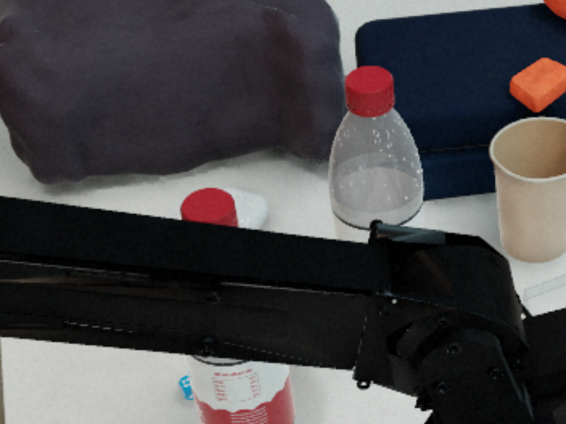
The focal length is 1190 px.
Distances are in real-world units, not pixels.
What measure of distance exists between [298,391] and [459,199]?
236 mm

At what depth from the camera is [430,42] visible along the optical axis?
39.56 inches

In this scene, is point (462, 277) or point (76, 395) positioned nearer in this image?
point (462, 277)

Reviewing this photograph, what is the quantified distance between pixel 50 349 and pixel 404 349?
47.4 cm

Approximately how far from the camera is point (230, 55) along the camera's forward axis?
96.3 cm

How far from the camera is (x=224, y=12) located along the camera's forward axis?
955 millimetres

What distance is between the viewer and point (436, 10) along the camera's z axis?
47.37 inches

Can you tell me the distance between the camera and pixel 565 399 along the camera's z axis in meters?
0.514

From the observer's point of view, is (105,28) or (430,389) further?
(105,28)

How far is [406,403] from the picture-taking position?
2.705ft

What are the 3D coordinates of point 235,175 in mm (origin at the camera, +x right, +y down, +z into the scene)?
(-41, -31, 1035)

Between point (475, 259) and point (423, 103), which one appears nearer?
point (475, 259)

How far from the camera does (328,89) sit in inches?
37.01

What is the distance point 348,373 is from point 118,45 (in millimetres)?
321

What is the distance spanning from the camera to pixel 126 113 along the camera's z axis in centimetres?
97.8

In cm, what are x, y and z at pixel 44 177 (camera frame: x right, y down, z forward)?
(-19.9, -2.9, 100.9)

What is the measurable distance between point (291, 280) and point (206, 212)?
18.6 centimetres
